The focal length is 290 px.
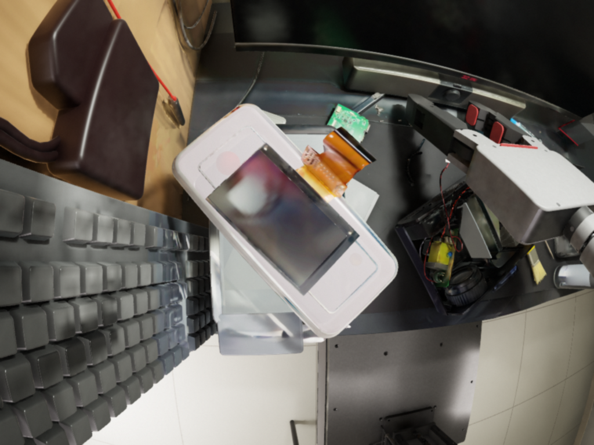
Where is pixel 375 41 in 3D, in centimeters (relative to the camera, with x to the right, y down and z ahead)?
(10.1, -23.4, 32.0)

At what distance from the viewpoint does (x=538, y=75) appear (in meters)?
0.31

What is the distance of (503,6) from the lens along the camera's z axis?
0.21m

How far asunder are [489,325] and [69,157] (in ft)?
5.35

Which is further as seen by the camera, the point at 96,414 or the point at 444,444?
the point at 444,444

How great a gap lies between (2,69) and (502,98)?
0.64m

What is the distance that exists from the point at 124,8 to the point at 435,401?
1.09 meters

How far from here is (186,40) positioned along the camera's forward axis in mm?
315

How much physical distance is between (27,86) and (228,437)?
137.8 cm

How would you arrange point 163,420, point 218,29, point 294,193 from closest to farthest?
point 294,193 → point 218,29 → point 163,420

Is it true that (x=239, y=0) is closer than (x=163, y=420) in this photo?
Yes

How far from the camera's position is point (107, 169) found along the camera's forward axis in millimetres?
146

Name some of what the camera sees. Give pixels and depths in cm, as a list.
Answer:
- black screen panel (290, 221): 20.7 cm

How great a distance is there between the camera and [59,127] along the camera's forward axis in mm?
118

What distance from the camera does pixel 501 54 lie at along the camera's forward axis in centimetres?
29.5

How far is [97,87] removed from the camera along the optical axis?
0.12 m

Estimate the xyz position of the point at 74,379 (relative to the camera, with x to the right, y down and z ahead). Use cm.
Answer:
(-10.8, 7.6, 9.8)

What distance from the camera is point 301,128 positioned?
26.3 cm
